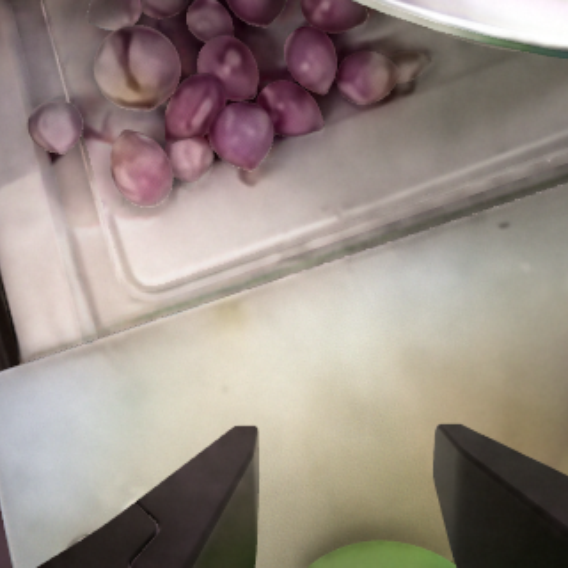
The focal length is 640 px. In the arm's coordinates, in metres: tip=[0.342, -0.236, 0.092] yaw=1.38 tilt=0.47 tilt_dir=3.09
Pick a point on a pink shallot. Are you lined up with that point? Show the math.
Pink shallot: at (135, 183)
Where the gripper would land: (338, 443)
Gap right in the picture ≈ -0.076 m
Gap up in the picture ≈ 0.097 m
Picture right, in the arm's axes = (cos(yaw), sin(yaw)) = (cos(1.38), sin(1.38)) = (0.190, 0.982)
Picture up, in the arm's axes = (-sin(yaw), cos(yaw)) = (-0.982, 0.190)
Move = gap right × picture right + gap up × picture up = -0.076 × (0.190, 0.982) + 0.097 × (-0.982, 0.190) = (-0.110, -0.056) m
Goal = tip + move = (0.342, -0.236) + (-0.110, -0.056) = (0.232, -0.292) m
Distance to move = √((-0.110)² + (-0.056)²) = 0.123 m
Lined up (within 0.02 m)? 0.123 ≥ 0.02, so no
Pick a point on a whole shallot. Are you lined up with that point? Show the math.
Whole shallot: at (128, 78)
Where the gripper would land: (338, 443)
Gap right in the picture ≈ -0.079 m
Gap up in the picture ≈ 0.139 m
Picture right, in the arm's axes = (cos(yaw), sin(yaw)) = (cos(1.38), sin(1.38)) = (0.190, 0.982)
Picture up, in the arm's axes = (-sin(yaw), cos(yaw)) = (-0.982, 0.190)
Move = gap right × picture right + gap up × picture up = -0.079 × (0.190, 0.982) + 0.139 × (-0.982, 0.190) = (-0.152, -0.051) m
Goal = tip + move = (0.342, -0.236) + (-0.152, -0.051) = (0.190, -0.287) m
Distance to move = √((-0.152)² + (-0.051)²) = 0.160 m
Lined up (within 0.02 m)? 0.160 ≥ 0.02, so no
